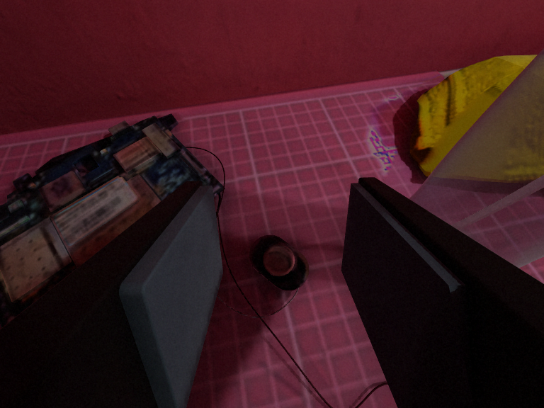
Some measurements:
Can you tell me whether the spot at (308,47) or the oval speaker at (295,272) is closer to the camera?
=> The oval speaker at (295,272), by the look of it.
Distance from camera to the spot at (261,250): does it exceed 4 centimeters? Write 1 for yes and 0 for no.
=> 1
